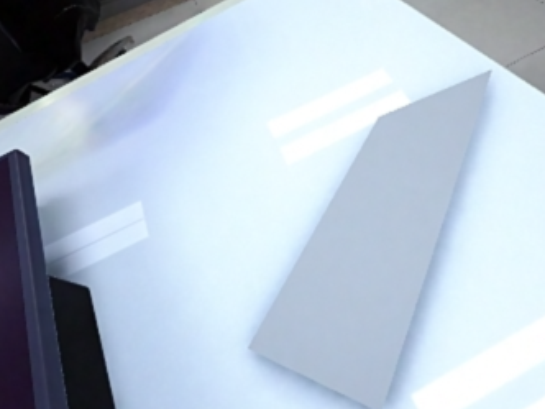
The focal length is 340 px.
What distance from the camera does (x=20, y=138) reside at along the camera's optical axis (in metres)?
0.308

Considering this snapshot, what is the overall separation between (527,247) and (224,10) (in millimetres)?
309

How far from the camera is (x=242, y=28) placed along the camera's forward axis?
0.976 ft

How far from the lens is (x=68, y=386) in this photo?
0.166m

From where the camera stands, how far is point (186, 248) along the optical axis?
0.213 m

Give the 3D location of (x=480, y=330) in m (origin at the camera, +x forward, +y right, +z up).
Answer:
(0.142, 0.098, -0.059)

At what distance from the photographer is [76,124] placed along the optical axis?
0.297 metres

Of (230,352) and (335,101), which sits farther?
(335,101)

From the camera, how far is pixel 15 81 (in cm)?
93.1

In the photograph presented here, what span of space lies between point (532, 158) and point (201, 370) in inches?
8.34

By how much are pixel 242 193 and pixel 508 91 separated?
18.3 cm

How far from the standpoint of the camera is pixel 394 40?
0.240 m

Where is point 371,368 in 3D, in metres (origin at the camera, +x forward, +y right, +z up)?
(0.140, 0.045, -0.070)

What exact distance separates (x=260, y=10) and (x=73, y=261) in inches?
9.57

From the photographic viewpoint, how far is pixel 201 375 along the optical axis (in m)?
0.177

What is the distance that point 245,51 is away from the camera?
11.11 inches

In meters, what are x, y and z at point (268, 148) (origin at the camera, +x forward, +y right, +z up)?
(0.229, 0.002, 0.038)

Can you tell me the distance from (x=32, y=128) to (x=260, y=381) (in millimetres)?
271

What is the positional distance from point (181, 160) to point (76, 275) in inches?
3.62
